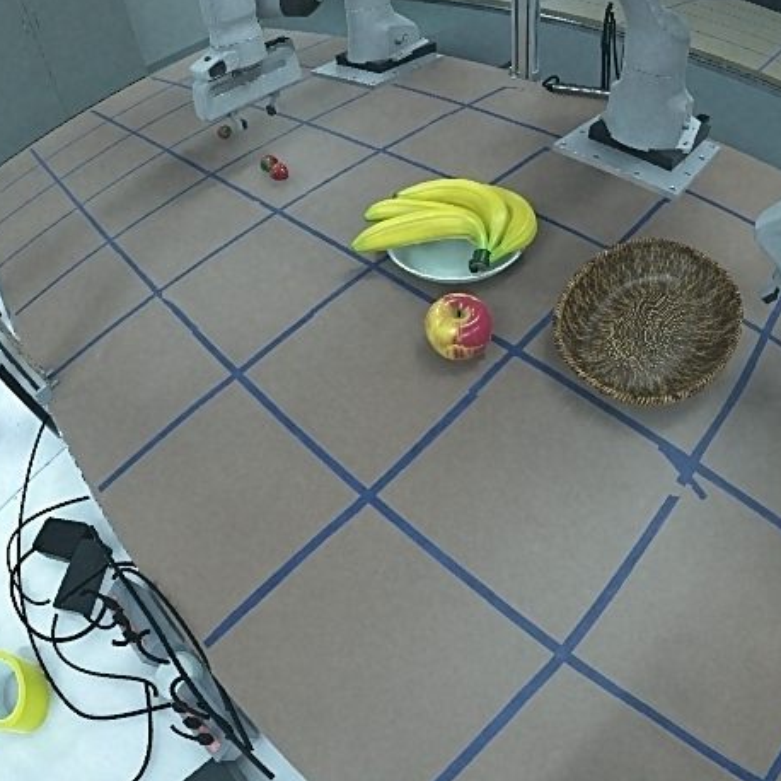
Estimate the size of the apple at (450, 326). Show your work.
Actual size ≈ 7.5 cm
Opposite edges: (425, 326), (492, 326)
Apparent size = 492 - 425 = 67 px
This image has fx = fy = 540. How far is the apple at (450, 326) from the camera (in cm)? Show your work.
Depth = focal length * actual size / apparent size = 540 * 7.5 / 67 = 60.4 cm
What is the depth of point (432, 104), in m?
1.065
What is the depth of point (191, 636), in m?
0.439
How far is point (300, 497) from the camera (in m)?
0.533
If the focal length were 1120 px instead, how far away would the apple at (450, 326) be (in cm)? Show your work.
Depth = focal length * actual size / apparent size = 1120 * 7.5 / 67 = 125.4 cm
